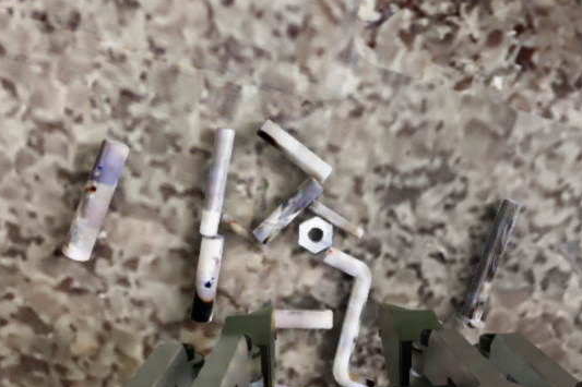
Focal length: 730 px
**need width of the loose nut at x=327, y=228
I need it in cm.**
Roughly 1.2 cm.

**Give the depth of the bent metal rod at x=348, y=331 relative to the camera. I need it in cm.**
Roughly 27.4 cm.

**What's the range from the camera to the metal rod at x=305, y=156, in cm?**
Roughly 26.2 cm.

